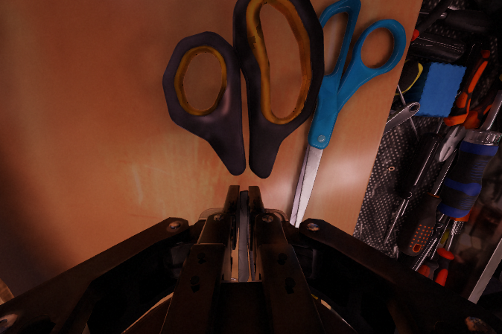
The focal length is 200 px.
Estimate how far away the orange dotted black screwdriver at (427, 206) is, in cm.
30.3
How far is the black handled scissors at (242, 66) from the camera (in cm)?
10.1
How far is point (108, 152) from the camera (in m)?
0.179
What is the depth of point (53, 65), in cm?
16.0
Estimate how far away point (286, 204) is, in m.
0.193
